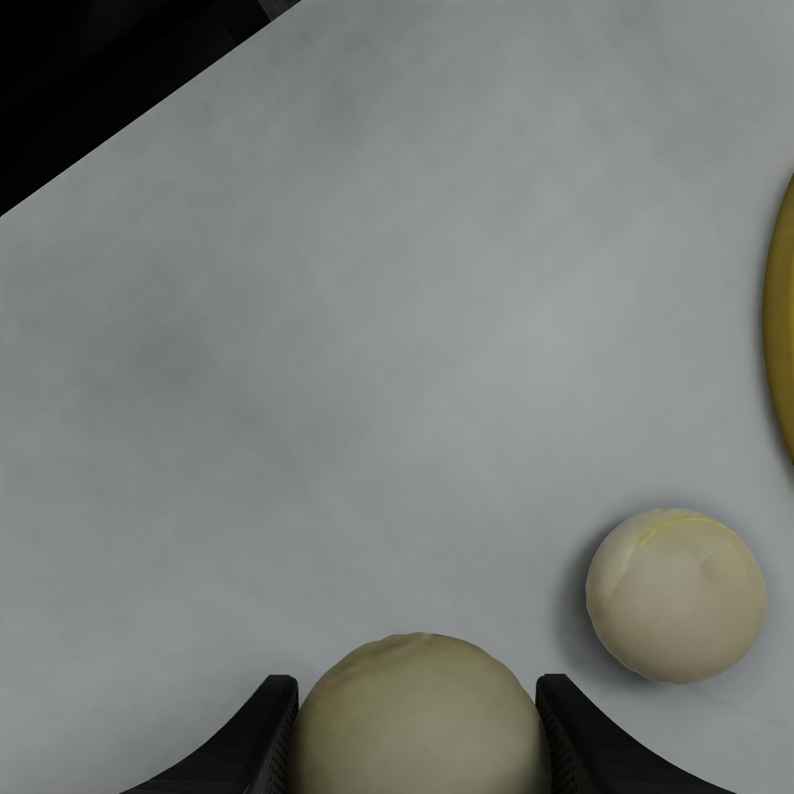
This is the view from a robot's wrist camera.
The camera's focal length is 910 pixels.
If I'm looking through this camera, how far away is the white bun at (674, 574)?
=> 25.6 centimetres
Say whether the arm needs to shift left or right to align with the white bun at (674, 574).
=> right
